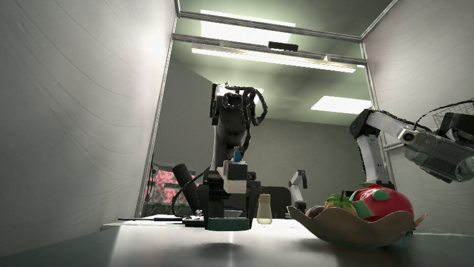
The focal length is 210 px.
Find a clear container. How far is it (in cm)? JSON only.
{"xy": [440, 161], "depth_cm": 41.5}
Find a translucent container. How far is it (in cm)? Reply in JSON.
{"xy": [265, 218], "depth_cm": 79.4}
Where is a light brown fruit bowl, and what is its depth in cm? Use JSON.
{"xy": [321, 226], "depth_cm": 37.3}
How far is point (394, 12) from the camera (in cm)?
114.6
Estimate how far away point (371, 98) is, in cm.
125.7
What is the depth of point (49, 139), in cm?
36.6
